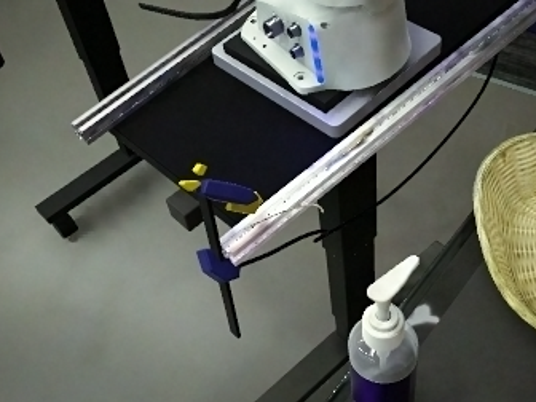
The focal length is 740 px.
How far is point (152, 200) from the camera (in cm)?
190.5
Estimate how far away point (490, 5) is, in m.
0.973
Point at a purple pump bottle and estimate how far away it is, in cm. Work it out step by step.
Location: (382, 398)
Edges: (351, 386), (415, 386)
Size in pixels = 415 − 351 = 64 px
Real size ≈ 4.5 cm
Depth = focal length × real size / size in pixels = 740 × 4.5 / 64 = 52.0 cm
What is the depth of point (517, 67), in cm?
202.1
